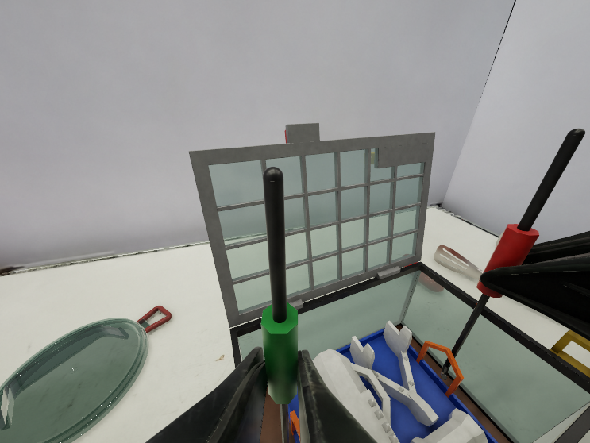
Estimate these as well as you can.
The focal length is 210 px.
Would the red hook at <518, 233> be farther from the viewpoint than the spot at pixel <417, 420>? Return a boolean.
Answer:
False
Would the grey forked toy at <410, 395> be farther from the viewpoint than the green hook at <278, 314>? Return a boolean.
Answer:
True
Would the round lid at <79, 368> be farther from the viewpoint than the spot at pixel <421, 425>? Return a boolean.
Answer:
True
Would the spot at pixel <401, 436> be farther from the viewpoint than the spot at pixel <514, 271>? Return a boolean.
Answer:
True
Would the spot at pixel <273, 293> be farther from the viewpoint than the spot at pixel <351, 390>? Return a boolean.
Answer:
False
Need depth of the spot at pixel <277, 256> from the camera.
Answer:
69 mm
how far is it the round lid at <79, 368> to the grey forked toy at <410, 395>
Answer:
372 mm
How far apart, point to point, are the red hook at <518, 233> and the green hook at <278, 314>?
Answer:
164 mm
